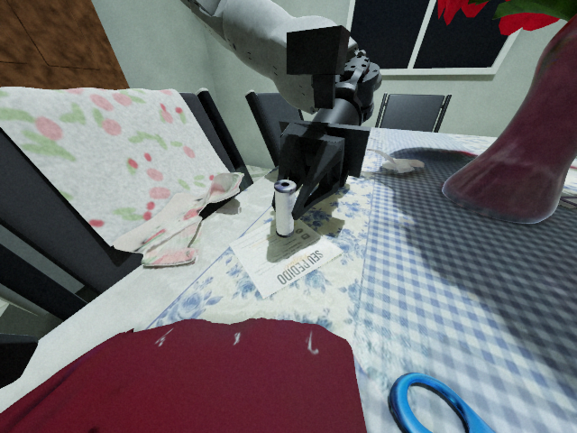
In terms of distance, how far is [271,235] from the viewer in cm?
21.9

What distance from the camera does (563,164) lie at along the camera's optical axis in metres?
0.221

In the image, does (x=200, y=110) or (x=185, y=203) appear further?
(x=200, y=110)

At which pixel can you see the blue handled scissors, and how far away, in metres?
(480, 426), 0.092 metres

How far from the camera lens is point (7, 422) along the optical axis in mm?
86

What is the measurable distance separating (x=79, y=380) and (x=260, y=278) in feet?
0.406

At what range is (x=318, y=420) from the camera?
0.294ft

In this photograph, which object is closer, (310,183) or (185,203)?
(310,183)

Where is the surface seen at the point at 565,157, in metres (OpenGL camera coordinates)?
(0.360, 0.077, -0.217)

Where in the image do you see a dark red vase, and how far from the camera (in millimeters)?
(548, 148), 218 millimeters

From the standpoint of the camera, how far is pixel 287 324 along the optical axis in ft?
0.430

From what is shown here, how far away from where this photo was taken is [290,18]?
0.892 feet

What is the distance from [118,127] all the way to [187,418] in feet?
1.030

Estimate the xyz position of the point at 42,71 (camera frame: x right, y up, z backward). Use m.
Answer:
(-1.507, 0.888, -1.027)

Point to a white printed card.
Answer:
[270,260]

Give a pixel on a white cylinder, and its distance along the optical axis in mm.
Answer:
(284, 204), 156 mm

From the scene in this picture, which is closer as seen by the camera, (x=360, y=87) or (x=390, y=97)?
(x=360, y=87)

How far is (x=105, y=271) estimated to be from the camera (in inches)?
8.22

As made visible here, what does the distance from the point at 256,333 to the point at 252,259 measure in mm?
77

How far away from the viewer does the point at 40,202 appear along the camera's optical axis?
17.4cm

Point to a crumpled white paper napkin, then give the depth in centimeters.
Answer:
(400,165), 37.4 centimeters

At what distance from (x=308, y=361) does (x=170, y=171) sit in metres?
0.311

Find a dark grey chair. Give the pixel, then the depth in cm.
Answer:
[412, 105], 105.0 cm
